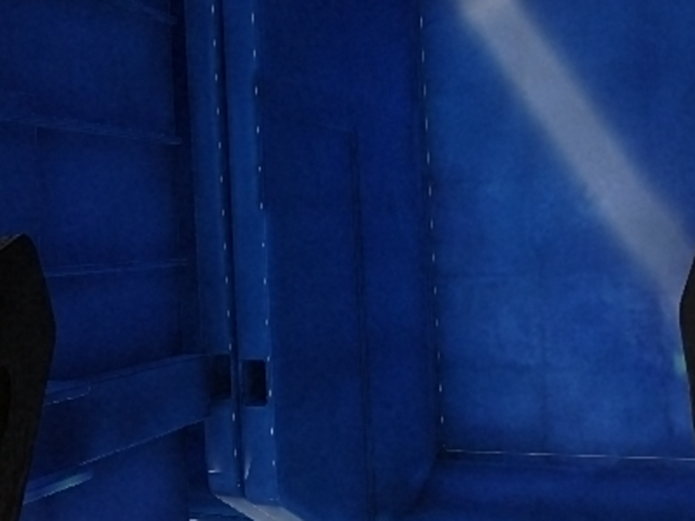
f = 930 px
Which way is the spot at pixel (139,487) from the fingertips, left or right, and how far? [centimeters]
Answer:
5.6cm to the left
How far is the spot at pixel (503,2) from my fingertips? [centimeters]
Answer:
roughly 25.3cm
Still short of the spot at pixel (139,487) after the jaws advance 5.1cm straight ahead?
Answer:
yes
